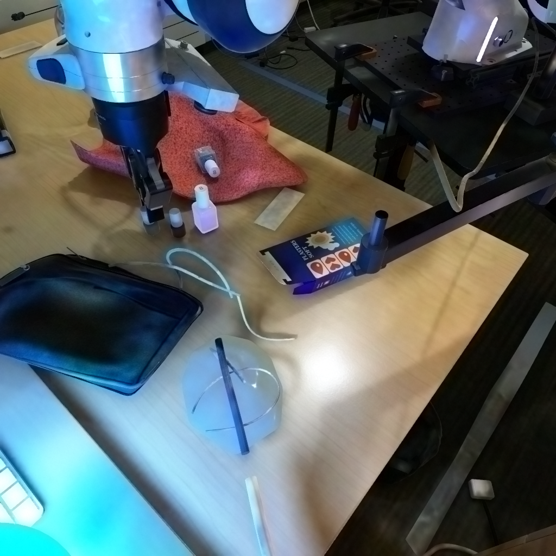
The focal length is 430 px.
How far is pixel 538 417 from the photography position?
4.002 ft

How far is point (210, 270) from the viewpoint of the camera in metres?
0.570

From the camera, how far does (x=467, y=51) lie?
814 mm

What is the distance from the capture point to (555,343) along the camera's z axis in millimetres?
1375

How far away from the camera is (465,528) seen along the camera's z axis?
104.1cm

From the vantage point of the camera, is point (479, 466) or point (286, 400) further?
point (479, 466)

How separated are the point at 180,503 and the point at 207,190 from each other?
367mm

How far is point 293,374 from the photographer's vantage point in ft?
1.563

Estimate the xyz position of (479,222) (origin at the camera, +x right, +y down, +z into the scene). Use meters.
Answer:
(0.805, -0.221, 1.727)

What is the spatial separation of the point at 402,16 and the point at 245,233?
2.832ft

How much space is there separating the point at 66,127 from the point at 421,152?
1.667 meters

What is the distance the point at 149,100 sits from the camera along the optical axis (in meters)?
0.437

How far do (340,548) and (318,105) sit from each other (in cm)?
201.1

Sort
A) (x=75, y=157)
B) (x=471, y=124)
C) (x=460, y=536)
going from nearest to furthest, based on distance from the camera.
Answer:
(x=75, y=157), (x=471, y=124), (x=460, y=536)

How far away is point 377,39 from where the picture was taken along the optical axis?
1.013 metres

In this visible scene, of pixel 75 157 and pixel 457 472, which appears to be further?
pixel 457 472

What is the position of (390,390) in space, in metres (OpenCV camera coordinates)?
(0.122, 0.121, 0.466)
